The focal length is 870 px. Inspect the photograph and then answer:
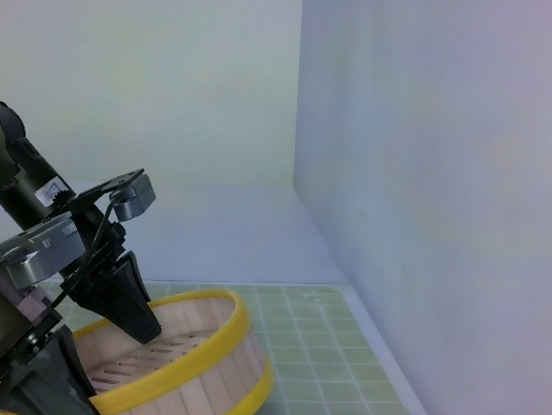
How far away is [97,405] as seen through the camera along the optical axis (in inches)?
22.42

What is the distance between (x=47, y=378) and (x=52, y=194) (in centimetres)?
23.7

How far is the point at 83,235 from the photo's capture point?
2.445 feet

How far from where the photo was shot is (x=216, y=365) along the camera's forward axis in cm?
60.7

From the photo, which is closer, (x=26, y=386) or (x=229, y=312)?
(x=26, y=386)

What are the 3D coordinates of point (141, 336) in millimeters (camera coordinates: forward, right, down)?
(772, -121, 115)

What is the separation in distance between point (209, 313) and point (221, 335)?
14.1 cm

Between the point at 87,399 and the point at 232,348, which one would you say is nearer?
the point at 87,399

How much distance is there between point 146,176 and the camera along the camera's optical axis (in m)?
0.76

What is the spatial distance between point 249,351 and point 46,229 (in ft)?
0.65

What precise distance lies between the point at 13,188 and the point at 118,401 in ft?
0.82

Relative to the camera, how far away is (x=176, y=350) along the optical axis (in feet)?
2.44

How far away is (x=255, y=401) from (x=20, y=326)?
18.3 centimetres

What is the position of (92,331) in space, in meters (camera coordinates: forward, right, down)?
(0.774, -0.166, 0.111)

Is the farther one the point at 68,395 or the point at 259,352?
the point at 259,352

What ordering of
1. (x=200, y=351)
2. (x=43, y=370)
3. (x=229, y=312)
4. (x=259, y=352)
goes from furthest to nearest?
(x=229, y=312) → (x=259, y=352) → (x=200, y=351) → (x=43, y=370)

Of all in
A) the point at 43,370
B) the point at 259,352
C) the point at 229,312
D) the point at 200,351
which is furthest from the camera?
the point at 229,312

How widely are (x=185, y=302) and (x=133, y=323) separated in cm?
5.2

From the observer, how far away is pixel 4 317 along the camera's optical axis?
0.54 meters

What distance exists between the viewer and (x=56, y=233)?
0.52m

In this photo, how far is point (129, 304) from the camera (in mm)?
768

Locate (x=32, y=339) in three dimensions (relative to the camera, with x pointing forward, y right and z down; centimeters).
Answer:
(55.2, -15.7, 8.5)

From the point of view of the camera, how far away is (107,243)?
75.3cm
